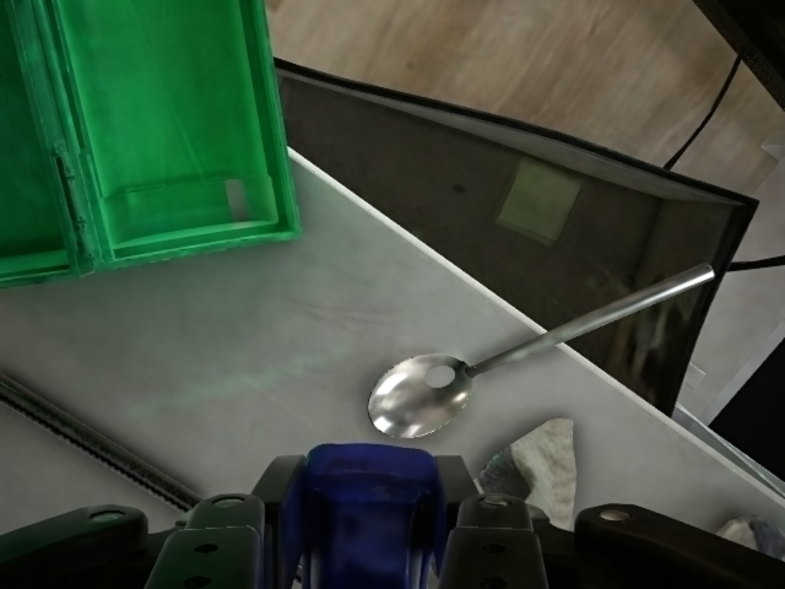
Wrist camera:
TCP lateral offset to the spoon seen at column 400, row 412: Right by 0.4 inches.
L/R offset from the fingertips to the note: Right by 4.7 inches.
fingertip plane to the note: 12.2 inches.
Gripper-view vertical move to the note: Up.
